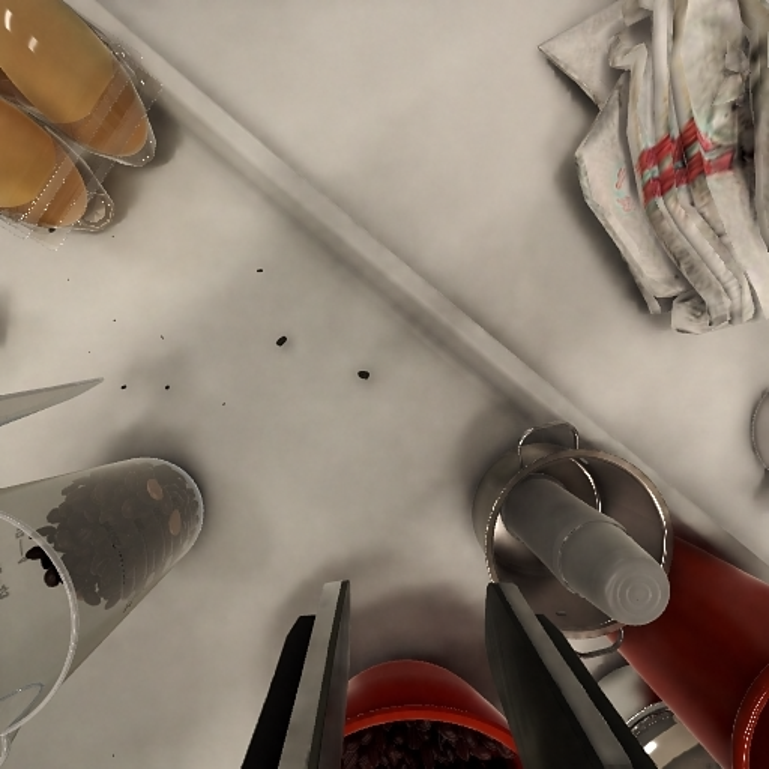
TCP centering move for the folded white towels at pixel (669,86):
0.125 meters right / 0.199 meters up
Own-frame vertical TCP shift toward the spot at (568,119):
up
the grey container at pixel (553,526) lateral side relative to the gripper:
right
